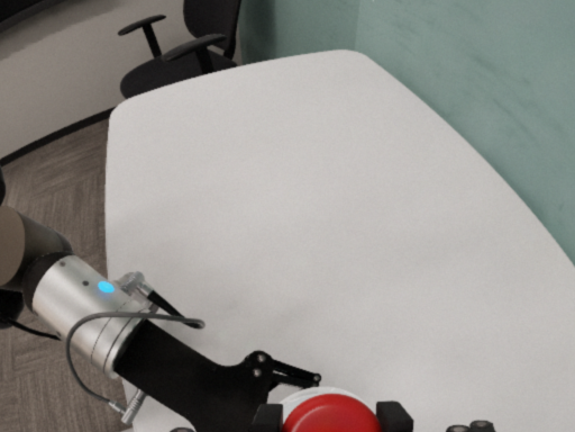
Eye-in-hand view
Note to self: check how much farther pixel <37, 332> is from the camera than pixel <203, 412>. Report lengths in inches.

1.2

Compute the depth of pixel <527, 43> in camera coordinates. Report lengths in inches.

13.1

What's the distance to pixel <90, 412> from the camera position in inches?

34.7

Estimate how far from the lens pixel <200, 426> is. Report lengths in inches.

7.0

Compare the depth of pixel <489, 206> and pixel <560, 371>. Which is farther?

pixel <489, 206>

